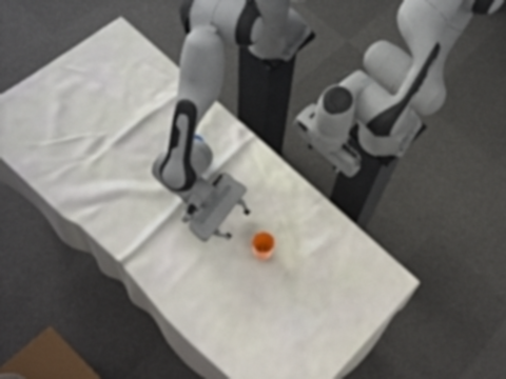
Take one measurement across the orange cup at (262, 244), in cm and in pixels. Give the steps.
True size ≈ 7.9 cm
Opposite edges: (258, 258), (266, 232)
Apparent size = sqrt((266 - 258)^2 + (258 - 232)^2) = 27 px
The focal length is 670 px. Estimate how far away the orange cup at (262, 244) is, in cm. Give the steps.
Depth = focal length * true size / apparent size = 670 * 7.9 / 27 = 196.0 cm
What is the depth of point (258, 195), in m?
2.072
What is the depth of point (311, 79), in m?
3.161
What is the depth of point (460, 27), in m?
1.737
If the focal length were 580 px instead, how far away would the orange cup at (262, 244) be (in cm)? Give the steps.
Depth = focal length * true size / apparent size = 580 * 7.9 / 27 = 169.7 cm
